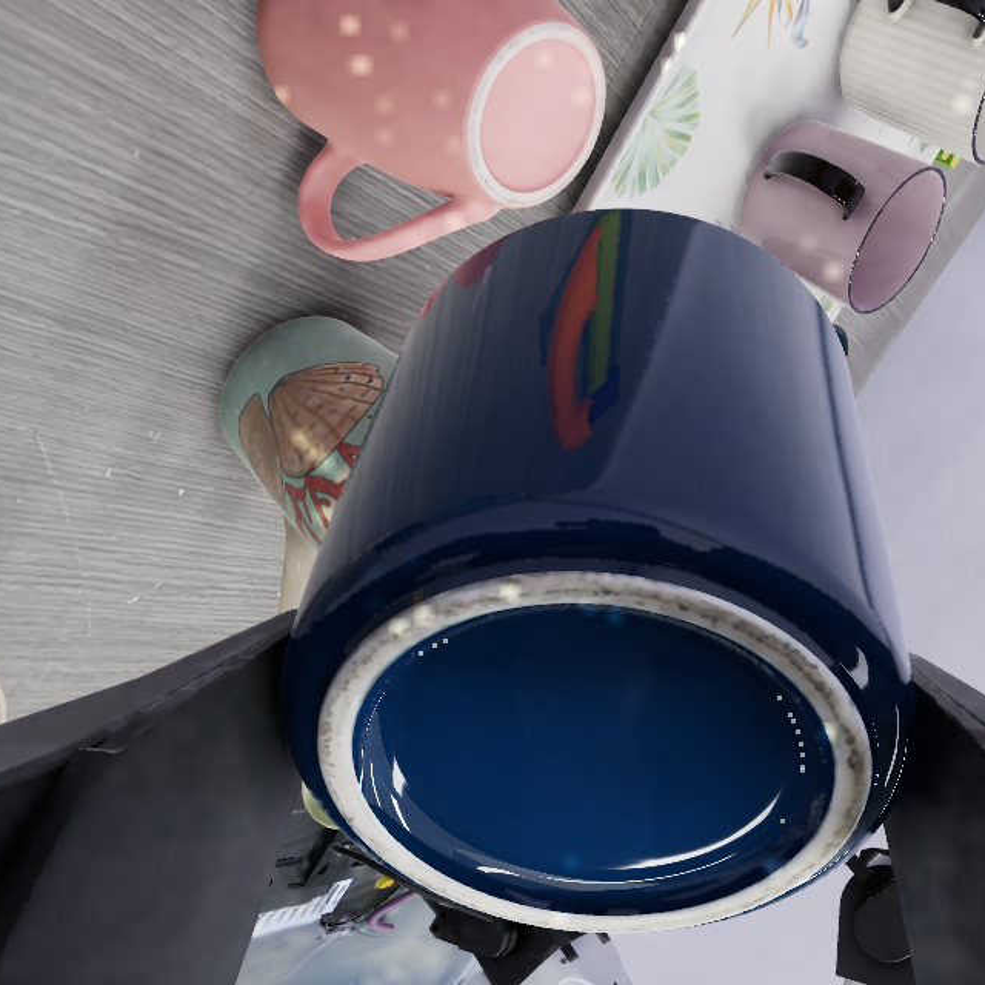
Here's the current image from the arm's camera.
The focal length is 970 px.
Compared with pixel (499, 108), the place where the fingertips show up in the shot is lower.
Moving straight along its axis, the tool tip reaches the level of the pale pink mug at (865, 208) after 39cm.
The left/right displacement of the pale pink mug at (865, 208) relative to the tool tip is 12cm right.
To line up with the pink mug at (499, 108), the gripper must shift left.
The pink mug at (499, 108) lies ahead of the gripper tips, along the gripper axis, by 20cm.
